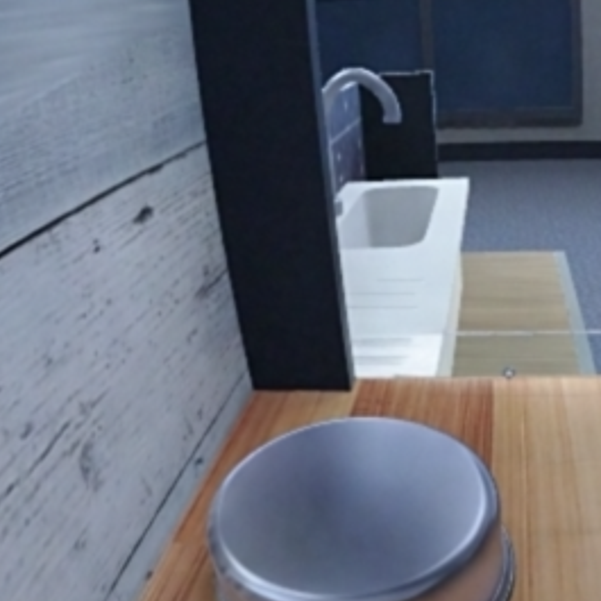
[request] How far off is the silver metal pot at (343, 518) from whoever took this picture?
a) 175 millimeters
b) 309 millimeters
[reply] a)
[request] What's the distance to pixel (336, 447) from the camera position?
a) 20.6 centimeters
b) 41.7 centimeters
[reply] a)
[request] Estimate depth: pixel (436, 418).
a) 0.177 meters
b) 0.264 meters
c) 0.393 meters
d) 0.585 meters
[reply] b)
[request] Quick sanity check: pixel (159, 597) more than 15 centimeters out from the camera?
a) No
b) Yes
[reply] b)
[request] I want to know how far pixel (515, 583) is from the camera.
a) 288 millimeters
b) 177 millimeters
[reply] b)
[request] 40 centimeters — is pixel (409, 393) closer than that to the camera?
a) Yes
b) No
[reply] a)
